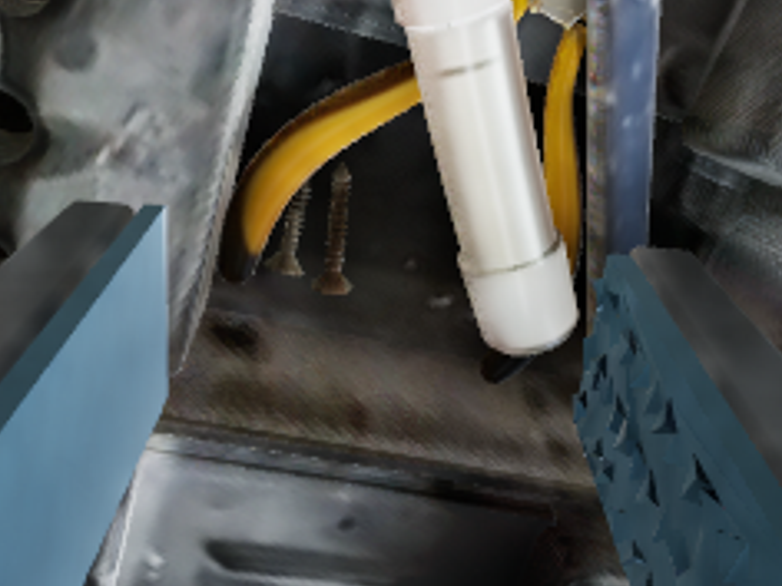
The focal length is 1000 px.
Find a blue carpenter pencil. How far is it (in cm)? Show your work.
Location: (617, 167)
Edge pixels: (587, 79), (655, 79)
Size in pixels = 655 - 587 = 68 px
Actual size: about 1.3 cm
Depth = focal length * actual size / size in pixels = 1000 * 1.3 / 68 = 19.1 cm
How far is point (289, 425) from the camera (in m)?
0.185
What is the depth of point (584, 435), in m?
0.092
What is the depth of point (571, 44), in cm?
18.7
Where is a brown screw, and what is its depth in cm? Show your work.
Location: (342, 286)
Edge pixels: (331, 182), (331, 294)
Size in pixels = 294 - 182 = 112 px
Actual size: about 2.4 cm
Depth = focal length * actual size / size in pixels = 1000 * 2.4 / 112 = 21.4 cm
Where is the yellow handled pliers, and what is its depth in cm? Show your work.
Location: (260, 203)
Edge pixels: (218, 251), (399, 63)
Size in pixels = sqrt((399 - 218)^2 + (251 - 63)^2) = 261 px
Actual size: about 5.1 cm
Depth = focal length * actual size / size in pixels = 1000 * 5.1 / 261 = 19.5 cm
